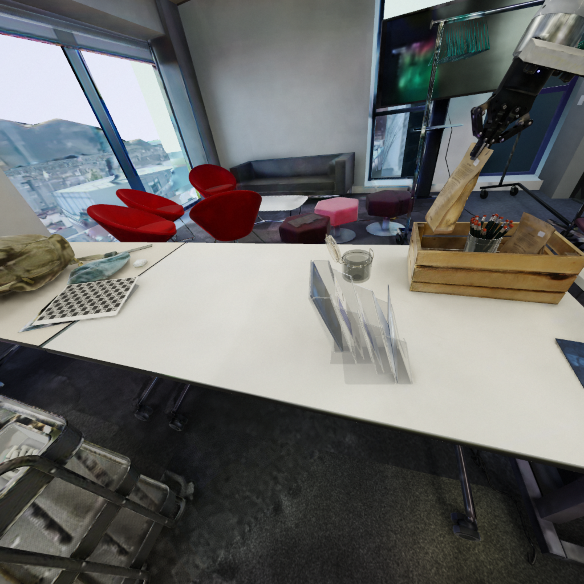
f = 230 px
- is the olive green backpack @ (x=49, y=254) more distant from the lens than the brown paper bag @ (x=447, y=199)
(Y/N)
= Y
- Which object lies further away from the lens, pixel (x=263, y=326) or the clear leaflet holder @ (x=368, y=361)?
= pixel (x=263, y=326)
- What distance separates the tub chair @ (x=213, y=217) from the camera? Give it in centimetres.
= 209.6
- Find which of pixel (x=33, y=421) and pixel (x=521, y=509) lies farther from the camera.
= pixel (x=521, y=509)
